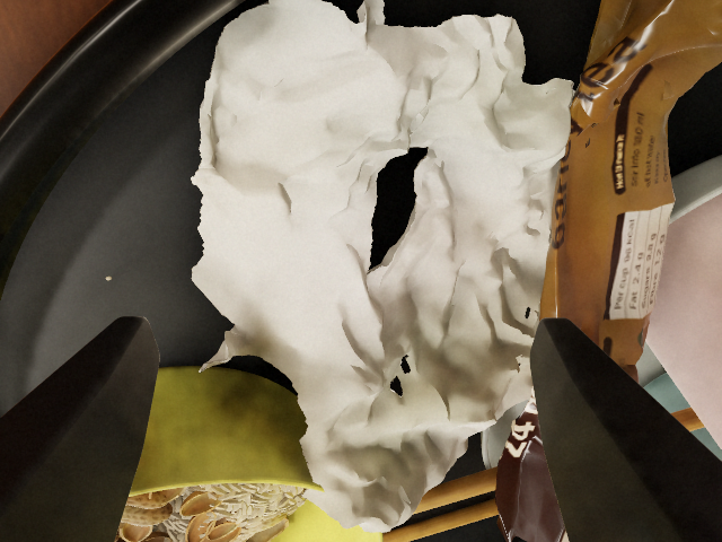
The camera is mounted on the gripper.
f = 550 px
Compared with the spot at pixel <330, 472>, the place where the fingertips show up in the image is higher.
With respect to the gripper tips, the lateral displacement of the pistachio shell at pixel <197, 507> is 5.0 centimeters to the left.
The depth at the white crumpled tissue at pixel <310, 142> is 10.8 centimeters.
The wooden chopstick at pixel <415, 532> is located 21.5 centimeters from the end effector's fingertips.
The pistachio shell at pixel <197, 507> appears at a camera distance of 18.0 centimeters.
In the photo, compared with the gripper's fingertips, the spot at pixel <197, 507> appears lower.
